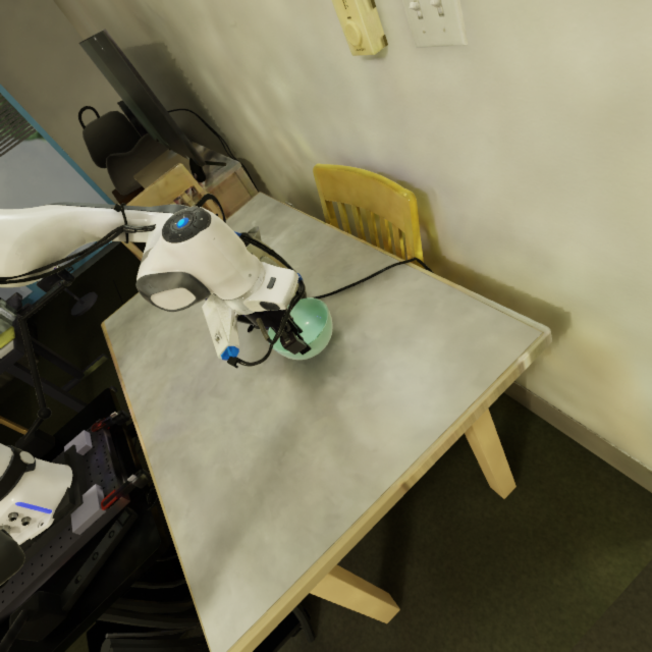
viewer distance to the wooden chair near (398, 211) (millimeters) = 969
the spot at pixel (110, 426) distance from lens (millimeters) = 1139
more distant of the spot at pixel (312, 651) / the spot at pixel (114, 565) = spot at pixel (312, 651)
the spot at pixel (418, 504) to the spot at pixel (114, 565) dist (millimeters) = 907
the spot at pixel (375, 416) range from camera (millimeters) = 768
